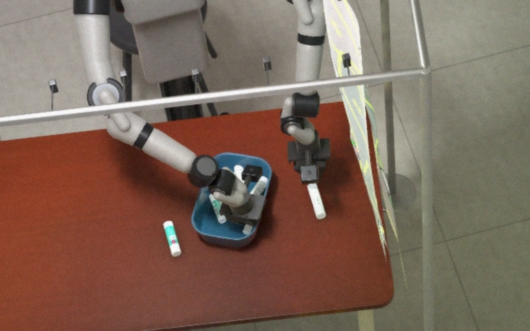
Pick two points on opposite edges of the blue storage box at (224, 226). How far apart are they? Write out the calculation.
True span ~ 16.3 cm
Edge pixels: (194, 206), (249, 243)
Span in pixels = sqrt((249 - 194)**2 + (243 - 206)**2) = 66 px
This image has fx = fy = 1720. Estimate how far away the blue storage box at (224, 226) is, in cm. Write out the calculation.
Distance from the camera = focal length * true span / span in pixels = 1720 * 16.3 / 66 = 424.8 cm
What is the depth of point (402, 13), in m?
5.48
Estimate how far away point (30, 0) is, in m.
5.64
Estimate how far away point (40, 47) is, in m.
5.53
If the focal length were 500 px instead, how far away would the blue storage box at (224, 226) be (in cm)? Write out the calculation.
Distance from the camera = focal length * true span / span in pixels = 500 * 16.3 / 66 = 123.5 cm
